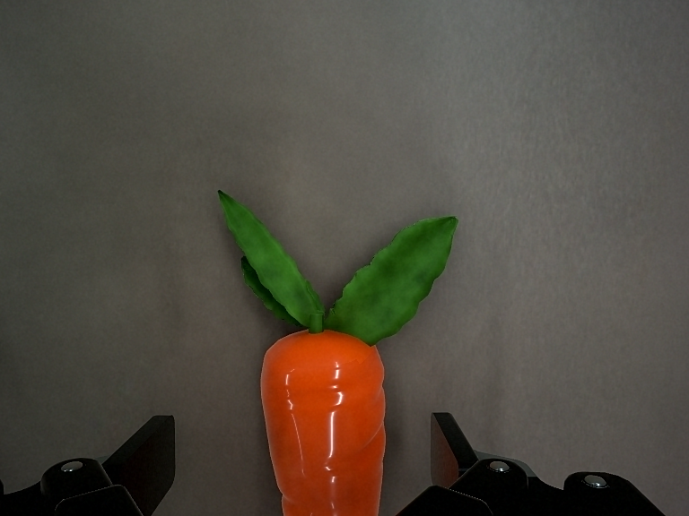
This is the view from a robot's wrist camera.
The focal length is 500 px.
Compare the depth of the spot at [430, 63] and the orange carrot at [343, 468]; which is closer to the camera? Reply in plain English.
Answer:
Of the spot at [430, 63] and the orange carrot at [343, 468], nearest the camera position is the orange carrot at [343, 468].
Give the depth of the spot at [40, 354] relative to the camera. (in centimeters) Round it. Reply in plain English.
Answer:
The spot at [40, 354] lies at roughly 20 cm from the camera.
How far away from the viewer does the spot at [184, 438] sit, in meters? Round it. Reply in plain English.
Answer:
The range from the camera to the spot at [184, 438] is 0.20 m.
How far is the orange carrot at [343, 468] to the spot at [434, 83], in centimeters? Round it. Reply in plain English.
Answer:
A string stretched from the orange carrot at [343, 468] to the spot at [434, 83] would measure 14 cm.
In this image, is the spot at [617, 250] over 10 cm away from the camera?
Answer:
Yes
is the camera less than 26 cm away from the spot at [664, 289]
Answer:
Yes
